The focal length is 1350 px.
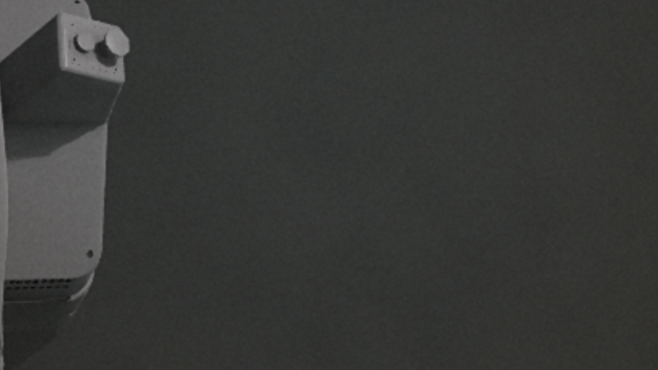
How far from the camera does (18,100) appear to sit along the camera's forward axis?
1.863 meters

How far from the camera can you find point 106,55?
1.825 meters

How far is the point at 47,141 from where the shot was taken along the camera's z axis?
1.948 metres

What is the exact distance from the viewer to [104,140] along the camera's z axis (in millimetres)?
1977

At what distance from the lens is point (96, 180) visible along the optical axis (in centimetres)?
198.6

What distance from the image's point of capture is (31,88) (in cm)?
183.5

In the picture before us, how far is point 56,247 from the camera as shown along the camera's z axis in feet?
6.530

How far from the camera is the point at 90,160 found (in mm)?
1976
